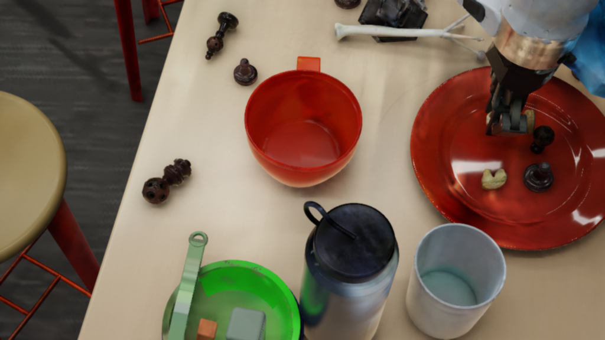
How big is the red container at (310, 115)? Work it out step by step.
Actual size ≈ 14.2 cm
Edge pixels: (266, 79), (340, 171)
Size in pixels = √((340 − 266)² + (171 − 79)²) = 118 px
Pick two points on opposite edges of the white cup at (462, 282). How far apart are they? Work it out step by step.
Actual size ≈ 9.1 cm
Edge pixels: (411, 272), (500, 291)
Size in pixels = √((500 − 411)² + (291 − 272)²) = 91 px
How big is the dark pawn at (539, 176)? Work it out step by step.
Actual size ≈ 3.7 cm
Edge pixels: (523, 182), (552, 173)
Size in pixels = √((552 − 523)² + (182 − 173)²) = 30 px
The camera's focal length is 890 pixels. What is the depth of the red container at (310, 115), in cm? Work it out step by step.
Depth = focal length × actual size / size in pixels = 890 × 14.2 / 118 = 107.1 cm
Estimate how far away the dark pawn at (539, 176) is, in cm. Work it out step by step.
Depth = focal length × actual size / size in pixels = 890 × 3.7 / 30 = 109.8 cm
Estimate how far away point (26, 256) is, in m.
1.865
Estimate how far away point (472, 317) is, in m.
0.918
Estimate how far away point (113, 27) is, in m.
2.403
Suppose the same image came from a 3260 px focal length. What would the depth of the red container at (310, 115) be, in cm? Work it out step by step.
Depth = focal length × actual size / size in pixels = 3260 × 14.2 / 118 = 392.3 cm
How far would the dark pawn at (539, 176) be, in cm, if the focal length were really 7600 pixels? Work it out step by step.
Depth = focal length × actual size / size in pixels = 7600 × 3.7 / 30 = 937.3 cm
